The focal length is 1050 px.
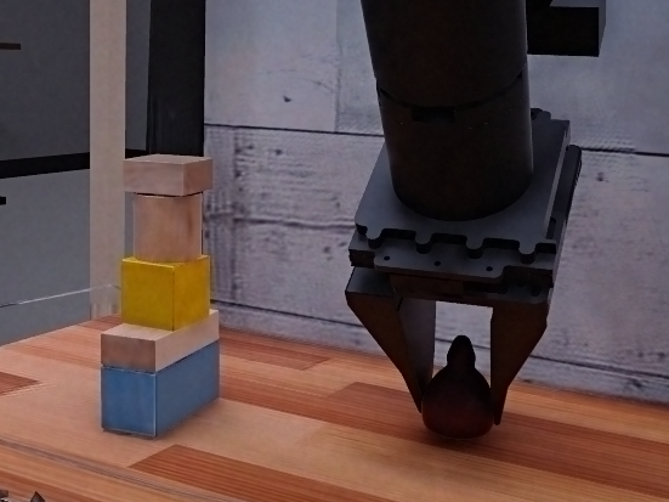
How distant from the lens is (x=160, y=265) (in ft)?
1.486

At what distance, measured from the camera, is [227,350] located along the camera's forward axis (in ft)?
1.921

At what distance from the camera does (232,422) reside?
0.472 meters

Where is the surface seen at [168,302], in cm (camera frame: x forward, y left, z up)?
(45.4, 7.2, -2.2)

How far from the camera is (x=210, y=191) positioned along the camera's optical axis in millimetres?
627

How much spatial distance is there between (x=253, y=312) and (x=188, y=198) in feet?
0.593

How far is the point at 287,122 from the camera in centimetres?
59.3

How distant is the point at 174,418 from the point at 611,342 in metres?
0.215

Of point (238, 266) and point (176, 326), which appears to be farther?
point (238, 266)

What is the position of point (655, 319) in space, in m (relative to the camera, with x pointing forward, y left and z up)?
(0.504, -0.153, -0.032)

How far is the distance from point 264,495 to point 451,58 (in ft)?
0.573

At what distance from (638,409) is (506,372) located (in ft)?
0.363

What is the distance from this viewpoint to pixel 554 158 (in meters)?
0.423

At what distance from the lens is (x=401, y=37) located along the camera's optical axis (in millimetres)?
352

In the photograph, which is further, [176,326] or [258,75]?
[258,75]

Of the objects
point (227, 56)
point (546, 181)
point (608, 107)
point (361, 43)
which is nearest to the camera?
point (546, 181)

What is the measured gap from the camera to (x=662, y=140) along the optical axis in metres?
0.490
